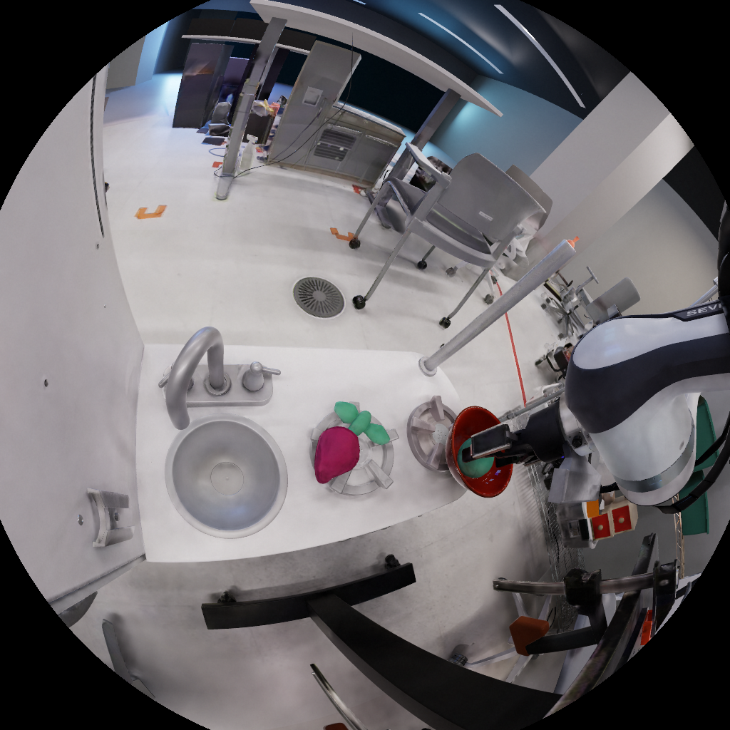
What's the distance to the toy tap knob at 253,381 from the camera position?
Answer: 0.329 meters
distance from the toy tap spout at 175,386 to the plush toy at 338,455?
Answer: 0.199 meters
What's the z-distance of the surface at 207,407 from the camera?
Answer: 0.322 meters
Estimate the distance between the camera and the toy sink basin at 214,458.
Answer: 0.344 meters
As seen in the photo, which lies farther from the camera: the surface at 76,314 or the plush toy at 338,455?
Answer: the plush toy at 338,455
The surface at 626,471 and the surface at 63,334: which is further from the camera?
Answer: the surface at 626,471
Are the camera and the toy tap spout at 175,386 less than 0.37 meters apart? Answer yes or no.
Answer: yes
